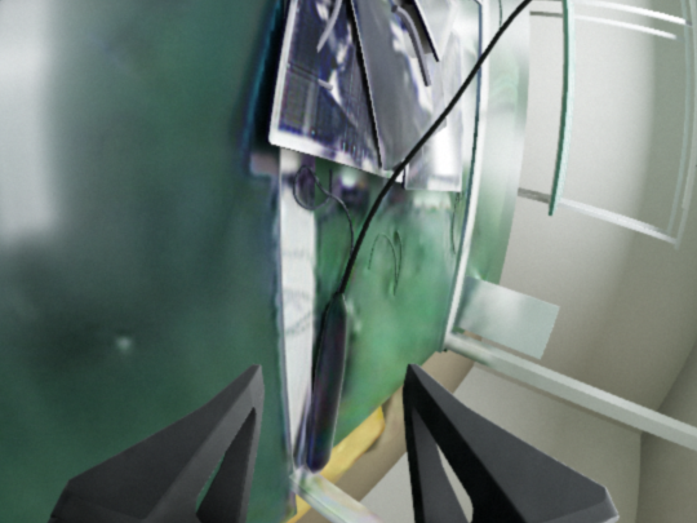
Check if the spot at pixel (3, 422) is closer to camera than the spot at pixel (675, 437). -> Yes.
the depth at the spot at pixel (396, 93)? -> About 27 cm.
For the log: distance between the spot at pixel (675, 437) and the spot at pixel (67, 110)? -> About 90 cm.
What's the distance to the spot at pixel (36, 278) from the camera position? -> About 12 cm.
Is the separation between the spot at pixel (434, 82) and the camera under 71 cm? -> Yes.
